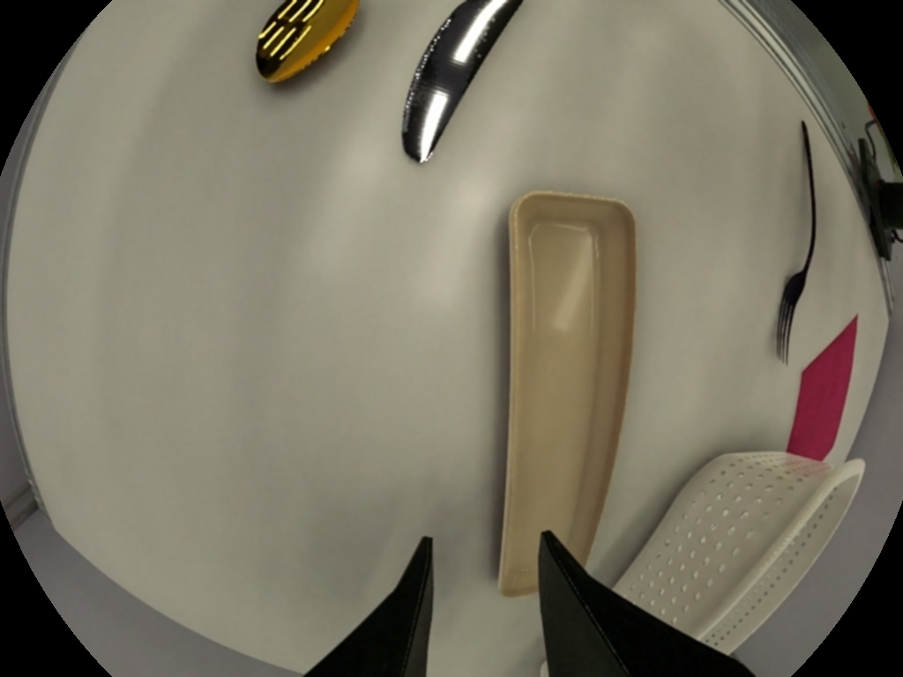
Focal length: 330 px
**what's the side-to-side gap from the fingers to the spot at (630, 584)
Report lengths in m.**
That's 0.111 metres right.

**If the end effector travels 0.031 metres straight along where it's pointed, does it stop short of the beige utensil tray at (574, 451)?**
Yes.

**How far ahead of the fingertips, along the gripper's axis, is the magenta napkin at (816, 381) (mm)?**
Roughly 79 millimetres ahead of the tips.

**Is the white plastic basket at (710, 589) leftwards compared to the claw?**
No.

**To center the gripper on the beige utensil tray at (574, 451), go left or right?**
right

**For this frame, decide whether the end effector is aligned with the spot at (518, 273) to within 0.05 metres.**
No.

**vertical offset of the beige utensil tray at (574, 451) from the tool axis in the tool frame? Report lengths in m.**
Move the gripper 0.024 metres up.

